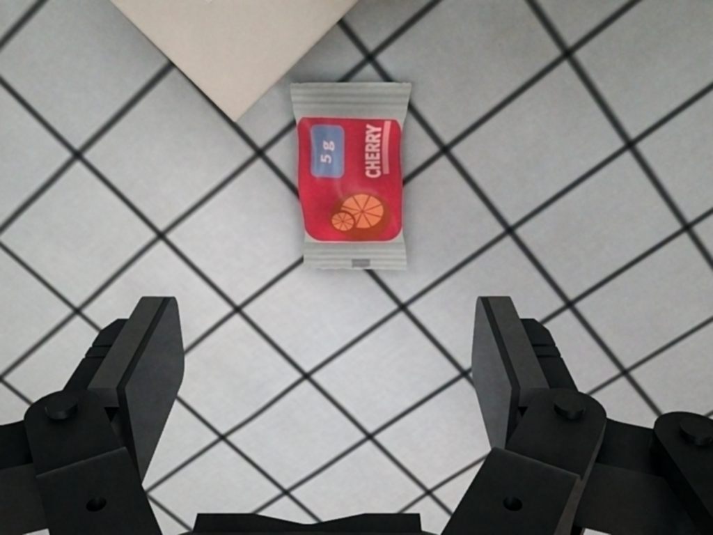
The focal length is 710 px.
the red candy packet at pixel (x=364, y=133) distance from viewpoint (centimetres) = 23
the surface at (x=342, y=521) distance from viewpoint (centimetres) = 10
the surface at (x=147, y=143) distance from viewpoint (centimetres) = 23
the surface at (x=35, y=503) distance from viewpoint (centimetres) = 12
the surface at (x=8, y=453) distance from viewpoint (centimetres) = 11
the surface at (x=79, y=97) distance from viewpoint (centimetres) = 23
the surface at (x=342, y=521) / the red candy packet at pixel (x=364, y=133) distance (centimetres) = 15
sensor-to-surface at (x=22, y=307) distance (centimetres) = 26
